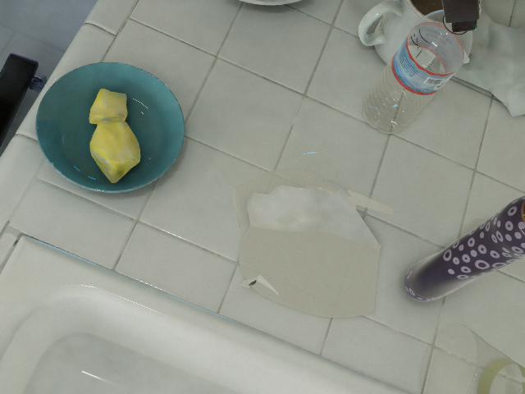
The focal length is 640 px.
What would you say the width of the plastic bag located at (321,246) is (millimeters)? Just the number. 152
